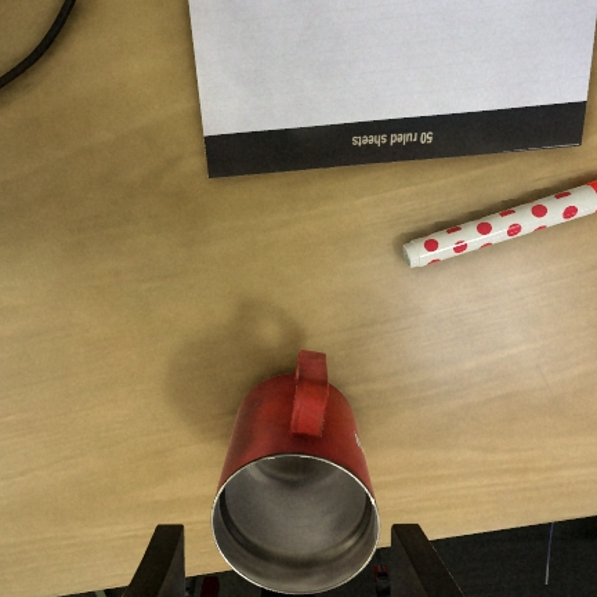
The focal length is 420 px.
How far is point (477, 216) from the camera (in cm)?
25.5
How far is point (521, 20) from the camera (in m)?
0.220
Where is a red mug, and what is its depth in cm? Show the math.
Position in the image: (285, 431)
Edge pixels: (215, 494), (364, 457)
Span in pixels = sqrt((364 - 215)**2 + (494 - 457)**2) = 154 px
Actual span ~ 8.2 cm
Distance = focal length * actual span / span in pixels = 420 * 8.2 / 154 = 22.4 cm
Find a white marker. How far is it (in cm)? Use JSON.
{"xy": [459, 243], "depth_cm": 24.3}
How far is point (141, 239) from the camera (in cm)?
27.2
